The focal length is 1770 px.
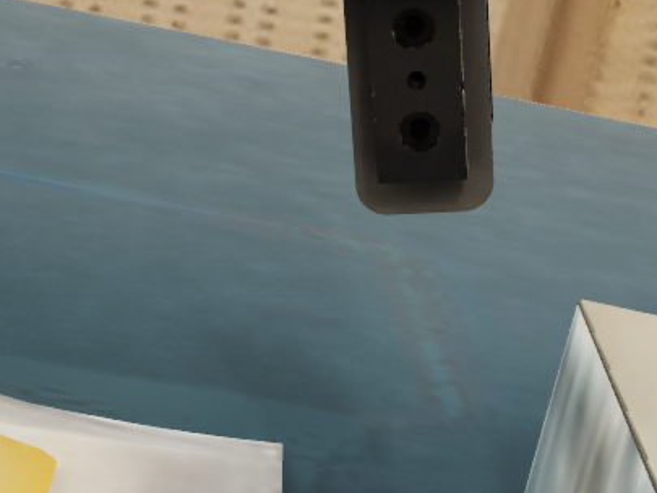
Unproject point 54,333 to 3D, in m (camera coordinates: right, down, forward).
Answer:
(-0.061, 0.019, 0.392)

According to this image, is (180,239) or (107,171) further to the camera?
(107,171)

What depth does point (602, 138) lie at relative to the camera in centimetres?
75.9

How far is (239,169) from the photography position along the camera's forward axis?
57.1 centimetres

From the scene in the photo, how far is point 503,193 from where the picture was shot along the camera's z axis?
2.032 feet

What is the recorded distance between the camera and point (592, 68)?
115.3cm

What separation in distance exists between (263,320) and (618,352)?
0.465 ft

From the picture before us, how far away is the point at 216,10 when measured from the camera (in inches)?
48.59

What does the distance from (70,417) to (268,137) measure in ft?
0.950

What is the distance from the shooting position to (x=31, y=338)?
0.386 m

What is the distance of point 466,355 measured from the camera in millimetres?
441

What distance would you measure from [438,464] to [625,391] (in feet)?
0.288

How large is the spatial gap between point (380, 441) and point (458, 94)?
12.0cm

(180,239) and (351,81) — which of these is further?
(180,239)

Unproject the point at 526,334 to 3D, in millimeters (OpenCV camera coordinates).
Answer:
(52, 23, 468)

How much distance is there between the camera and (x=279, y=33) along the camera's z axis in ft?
3.995

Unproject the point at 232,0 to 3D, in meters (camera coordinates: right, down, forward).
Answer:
(-0.066, -0.170, 1.228)

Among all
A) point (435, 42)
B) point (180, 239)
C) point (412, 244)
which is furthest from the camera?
point (412, 244)

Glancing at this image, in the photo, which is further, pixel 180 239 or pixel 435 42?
pixel 180 239

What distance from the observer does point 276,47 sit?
1221mm

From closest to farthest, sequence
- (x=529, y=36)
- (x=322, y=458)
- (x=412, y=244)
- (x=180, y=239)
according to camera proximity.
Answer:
(x=322, y=458) → (x=180, y=239) → (x=412, y=244) → (x=529, y=36)

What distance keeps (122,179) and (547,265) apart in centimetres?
13.1

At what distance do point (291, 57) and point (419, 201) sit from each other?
1.659ft
